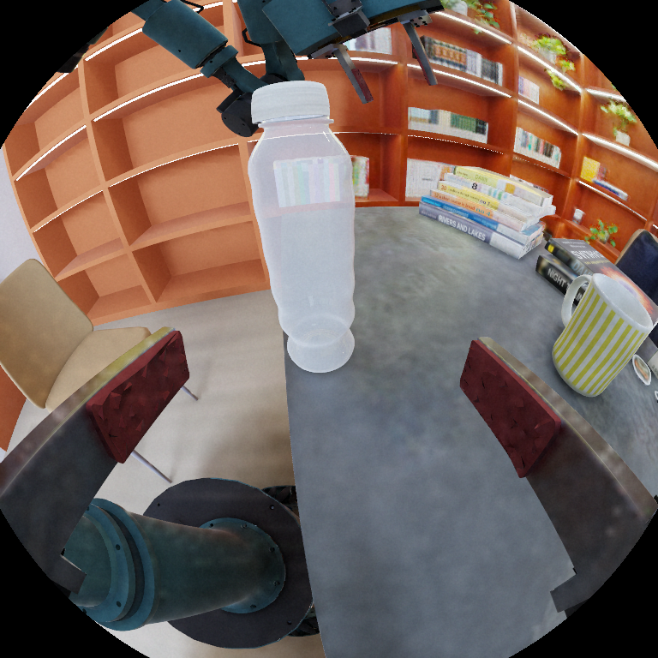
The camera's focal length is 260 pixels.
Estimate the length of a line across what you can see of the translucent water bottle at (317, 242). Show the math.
Real size ≈ 5.4 cm
Endpoints: (263, 251), (354, 236)
Apparent size = √((354 − 263)² + (251 − 236)²) = 92 px
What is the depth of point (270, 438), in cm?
90.6
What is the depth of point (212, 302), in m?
1.567
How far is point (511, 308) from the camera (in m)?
0.254
